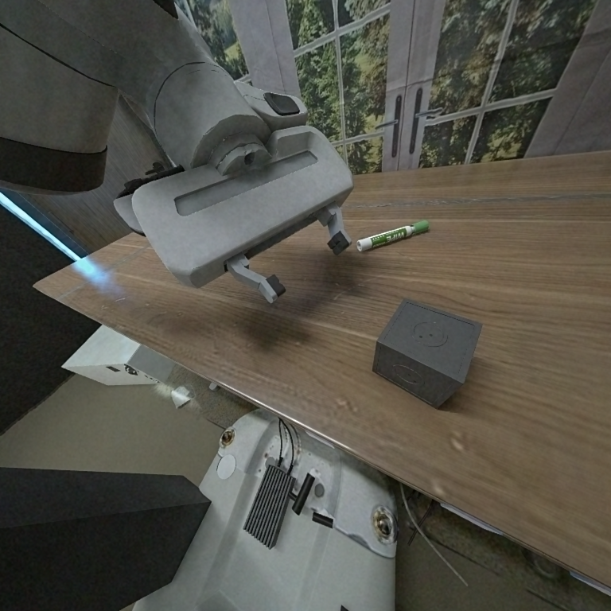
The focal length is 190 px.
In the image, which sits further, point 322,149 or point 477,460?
point 322,149

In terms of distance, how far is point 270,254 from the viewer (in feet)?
1.213

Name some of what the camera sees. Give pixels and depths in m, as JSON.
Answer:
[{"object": "dark grey block", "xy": [443, 342], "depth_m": 0.131}]

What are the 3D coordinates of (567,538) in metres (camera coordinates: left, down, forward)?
(-0.141, 0.125, 0.100)

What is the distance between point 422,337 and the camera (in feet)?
0.448

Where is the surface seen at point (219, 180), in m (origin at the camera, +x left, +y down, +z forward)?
(0.069, -0.100, 0.150)

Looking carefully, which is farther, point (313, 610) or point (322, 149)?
point (313, 610)

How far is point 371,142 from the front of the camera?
558 millimetres

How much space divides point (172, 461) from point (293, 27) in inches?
64.27

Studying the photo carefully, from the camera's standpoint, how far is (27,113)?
111mm

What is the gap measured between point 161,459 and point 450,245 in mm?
1416

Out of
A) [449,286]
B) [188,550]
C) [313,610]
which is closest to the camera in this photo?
[449,286]

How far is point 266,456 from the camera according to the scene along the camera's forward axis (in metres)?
0.580

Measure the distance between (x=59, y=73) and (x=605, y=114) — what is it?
0.852m

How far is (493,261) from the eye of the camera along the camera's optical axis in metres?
0.247

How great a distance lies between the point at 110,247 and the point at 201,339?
63.9cm

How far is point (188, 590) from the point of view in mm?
417

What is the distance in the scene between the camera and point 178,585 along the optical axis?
42.4 cm
